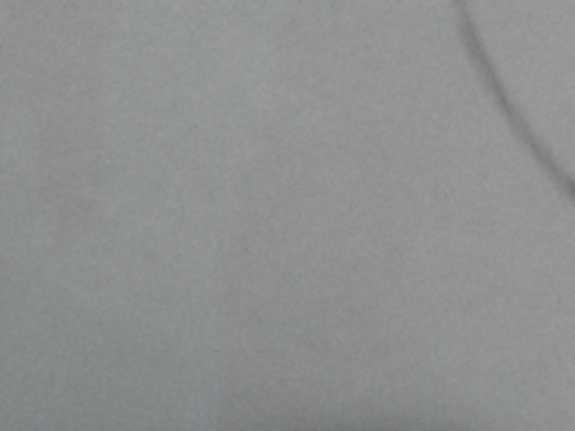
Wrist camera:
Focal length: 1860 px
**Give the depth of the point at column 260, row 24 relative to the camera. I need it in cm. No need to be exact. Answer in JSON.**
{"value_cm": 13}

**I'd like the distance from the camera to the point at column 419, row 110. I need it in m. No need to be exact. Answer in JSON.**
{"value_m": 0.13}

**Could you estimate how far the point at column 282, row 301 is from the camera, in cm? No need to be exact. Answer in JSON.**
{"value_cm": 12}

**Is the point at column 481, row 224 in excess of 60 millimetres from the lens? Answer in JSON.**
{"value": true}

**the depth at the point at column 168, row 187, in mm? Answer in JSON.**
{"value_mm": 126}

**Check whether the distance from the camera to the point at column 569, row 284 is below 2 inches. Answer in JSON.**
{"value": false}

